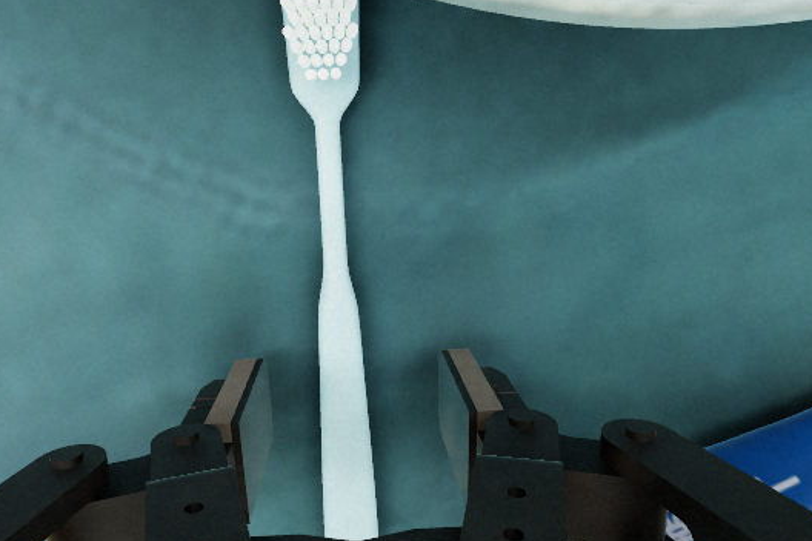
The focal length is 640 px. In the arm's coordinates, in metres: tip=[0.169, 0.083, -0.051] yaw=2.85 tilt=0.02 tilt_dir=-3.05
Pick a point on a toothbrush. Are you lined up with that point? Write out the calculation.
Toothbrush: at (352, 509)
Going straight down, the gripper lands at: (353, 389)
Error right in the image ≈ -0.002 m
Error up in the image ≈ -0.035 m
Image right, in the arm's axes = (cos(yaw), sin(yaw)) = (cos(2.85), sin(2.85)) = (-0.958, 0.287)
Image up, in the arm's axes = (-sin(yaw), cos(yaw)) = (-0.287, -0.958)
Move = error right × image right + error up × image up = -0.002 × (-0.958, 0.287) + (-0.035) × (-0.287, -0.958) = (0.012, 0.033) m
New position = tip + move = (0.169, 0.083) + (0.012, 0.033) = (0.181, 0.116) m
Length of the move = √(0.012² + 0.033²) = 0.035 m
Lined up (within 0.02 m)? 0.035 ≥ 0.02, so no
